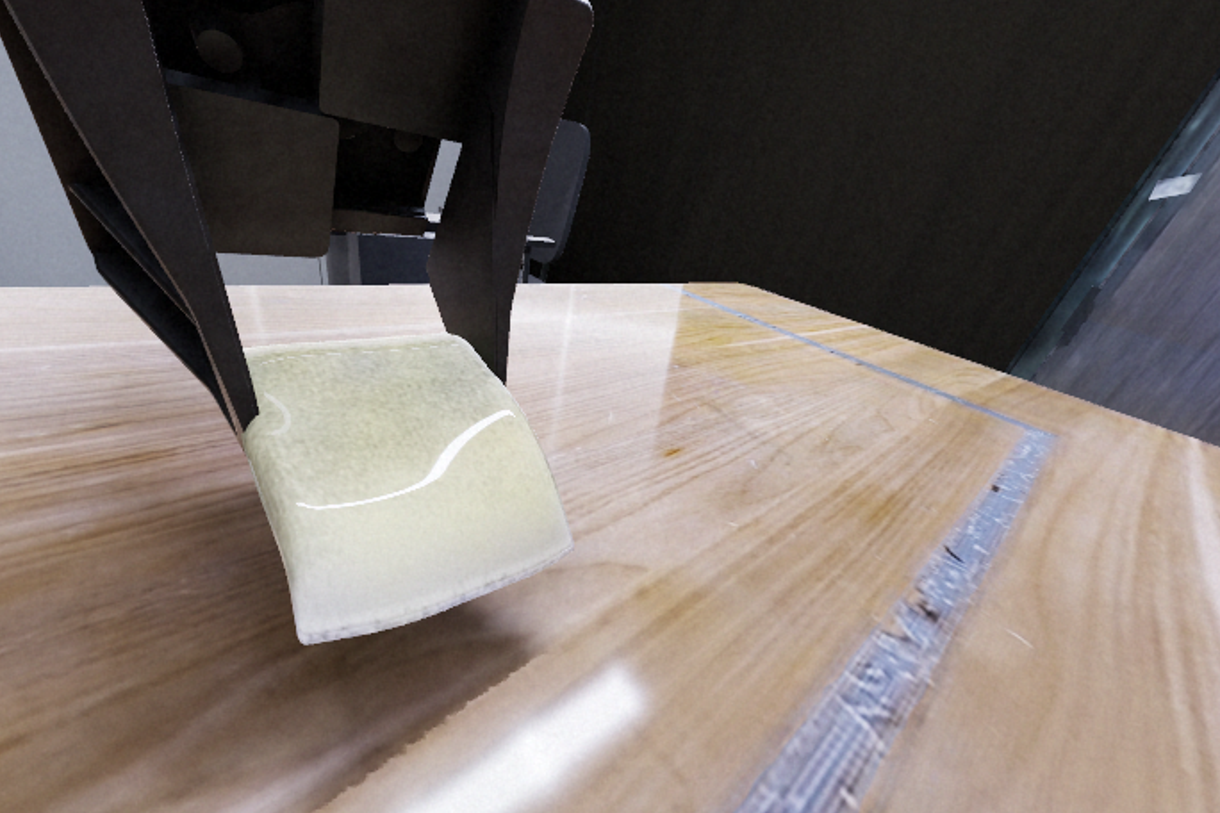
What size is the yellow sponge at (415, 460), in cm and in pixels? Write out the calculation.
True span ≈ 7.0 cm
Opposite edges: (262, 504), (531, 427)
Span in pixels = sqrt((531 - 262)^2 + (504 - 427)^2) = 280 px
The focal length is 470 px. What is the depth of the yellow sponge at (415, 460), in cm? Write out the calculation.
Distance from the camera = focal length * true span / span in pixels = 470 * 7.0 / 280 = 11.8 cm
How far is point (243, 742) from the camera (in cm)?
11.2
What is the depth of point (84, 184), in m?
0.11
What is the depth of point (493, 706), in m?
0.13
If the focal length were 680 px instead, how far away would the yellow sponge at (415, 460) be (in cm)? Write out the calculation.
Distance from the camera = focal length * true span / span in pixels = 680 * 7.0 / 280 = 17.0 cm
